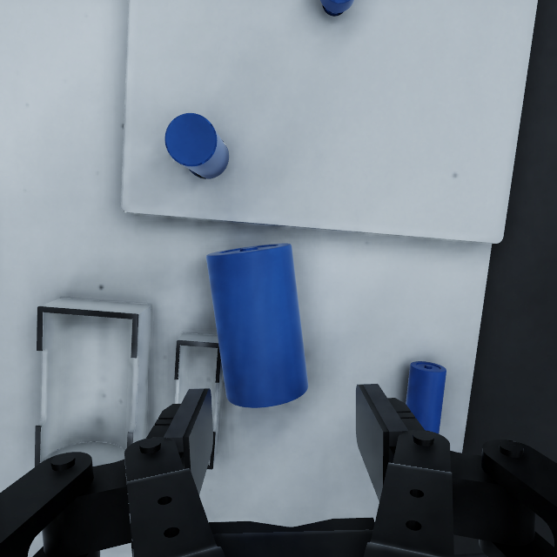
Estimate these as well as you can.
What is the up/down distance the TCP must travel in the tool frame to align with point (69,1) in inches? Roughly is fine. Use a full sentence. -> Viewed through the wrist-mounted camera, point (69,1) is displaced vertically from the gripper's boresight by 6 inches up.
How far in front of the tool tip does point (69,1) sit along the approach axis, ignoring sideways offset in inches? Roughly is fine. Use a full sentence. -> Measured along the approach axis, the fingertips are short of point (69,1) by 2 inches.
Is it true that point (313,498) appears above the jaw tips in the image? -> No.
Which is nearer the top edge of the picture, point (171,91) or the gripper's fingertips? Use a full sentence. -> Point (171,91) is closer to the top edge than the gripper's fingertips.
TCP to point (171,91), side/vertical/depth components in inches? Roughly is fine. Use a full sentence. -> The displacement from the fingertips to point (171,91) in the end-effector frame is 2 inches left, 4 inches up and 1 inch forward.
